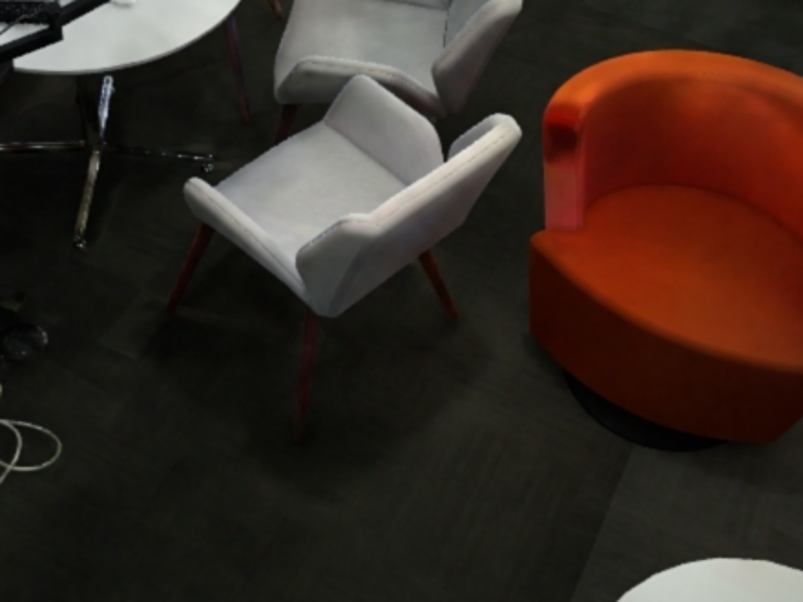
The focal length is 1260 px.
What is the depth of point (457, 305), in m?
3.49
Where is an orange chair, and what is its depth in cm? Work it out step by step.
Pixel: (787, 245)
Endpoints: (733, 56), (733, 441)
Apparent size = 441 - 56 = 385 px
True size ≈ 95.1 cm
Distance = focal length · true size / apparent size = 1260 · 95.1 / 385 = 311.2 cm
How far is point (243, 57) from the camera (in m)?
4.15
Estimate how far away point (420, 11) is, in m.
3.63
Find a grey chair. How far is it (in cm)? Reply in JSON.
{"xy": [364, 196], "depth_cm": 311.3}
